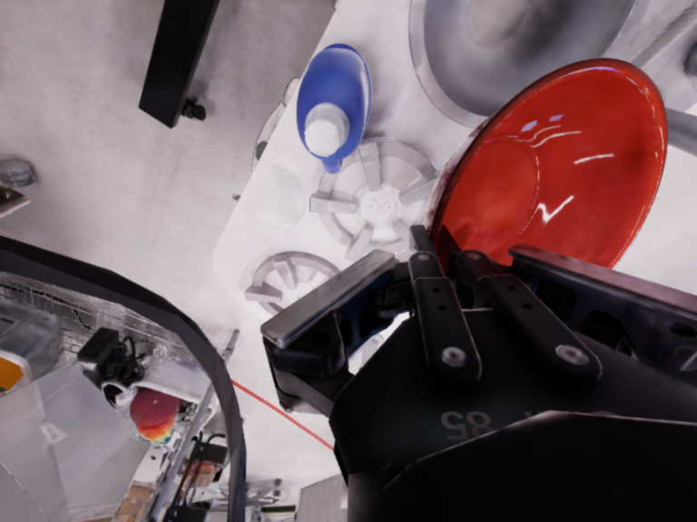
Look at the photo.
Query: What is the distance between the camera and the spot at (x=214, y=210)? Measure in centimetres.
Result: The spot at (x=214, y=210) sits about 85.6 cm away.
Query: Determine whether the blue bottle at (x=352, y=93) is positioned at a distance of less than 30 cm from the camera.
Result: Yes
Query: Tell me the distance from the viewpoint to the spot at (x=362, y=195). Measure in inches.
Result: 11.9 in.
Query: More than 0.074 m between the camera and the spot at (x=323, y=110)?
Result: Yes
